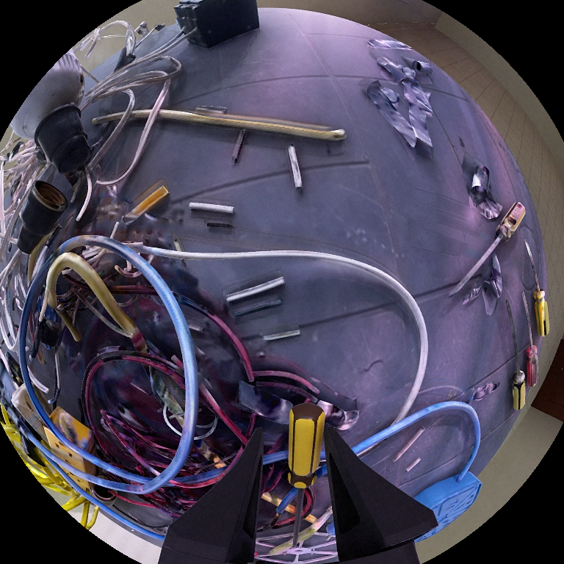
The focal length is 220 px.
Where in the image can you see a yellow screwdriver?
[305,427]

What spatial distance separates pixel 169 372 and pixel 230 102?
0.201 metres

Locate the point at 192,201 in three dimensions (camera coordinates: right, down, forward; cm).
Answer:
(-6.1, -5.4, 13.1)

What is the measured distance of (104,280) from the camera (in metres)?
0.121

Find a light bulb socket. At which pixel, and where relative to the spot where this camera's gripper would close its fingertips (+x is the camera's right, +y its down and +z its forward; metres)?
[73, 156], offset (-0.162, -0.176, -0.012)

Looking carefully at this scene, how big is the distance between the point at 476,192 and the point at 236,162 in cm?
20.7

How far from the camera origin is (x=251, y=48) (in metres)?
0.133

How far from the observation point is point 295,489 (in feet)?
0.348

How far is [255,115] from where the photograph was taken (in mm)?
132

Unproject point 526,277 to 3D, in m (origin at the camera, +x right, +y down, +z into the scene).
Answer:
(0.270, -0.004, 0.129)

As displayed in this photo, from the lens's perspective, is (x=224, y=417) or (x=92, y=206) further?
(x=92, y=206)

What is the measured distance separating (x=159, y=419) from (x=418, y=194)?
0.873ft

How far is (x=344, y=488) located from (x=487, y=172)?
0.841 feet

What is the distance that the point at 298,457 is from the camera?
9.2 centimetres

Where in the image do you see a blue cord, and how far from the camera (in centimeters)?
(189, 346), 9.2 centimeters

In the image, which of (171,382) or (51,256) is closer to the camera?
(51,256)

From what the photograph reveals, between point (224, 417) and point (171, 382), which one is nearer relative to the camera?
point (224, 417)

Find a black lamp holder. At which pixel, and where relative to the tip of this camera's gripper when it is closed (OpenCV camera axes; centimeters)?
[49, 211], offset (-18.0, -13.6, -1.1)

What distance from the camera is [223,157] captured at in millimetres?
131

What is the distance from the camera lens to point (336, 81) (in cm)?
13.2

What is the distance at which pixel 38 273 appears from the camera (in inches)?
2.94
